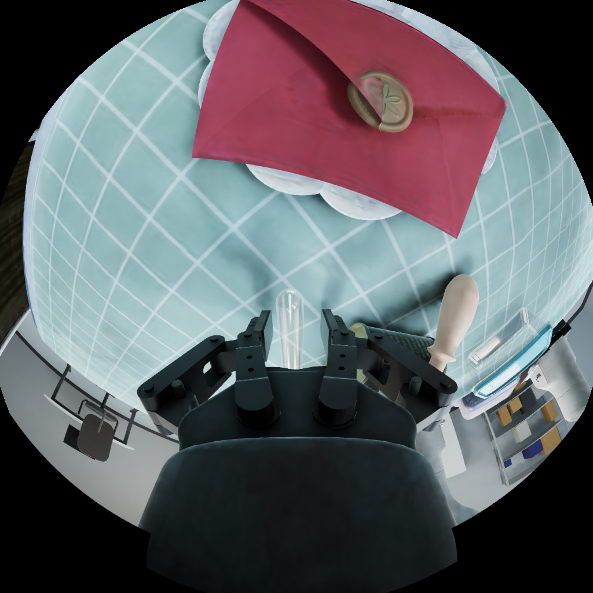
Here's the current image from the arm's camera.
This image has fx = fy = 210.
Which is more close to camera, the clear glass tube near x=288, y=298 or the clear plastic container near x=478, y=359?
clear glass tube
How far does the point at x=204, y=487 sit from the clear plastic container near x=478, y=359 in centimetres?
32.2
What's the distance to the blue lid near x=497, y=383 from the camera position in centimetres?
19.4
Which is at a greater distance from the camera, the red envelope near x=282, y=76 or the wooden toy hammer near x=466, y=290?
wooden toy hammer
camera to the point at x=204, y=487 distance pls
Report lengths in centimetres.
2.0
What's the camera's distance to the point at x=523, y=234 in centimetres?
11.2
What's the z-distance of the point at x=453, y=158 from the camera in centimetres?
8.0
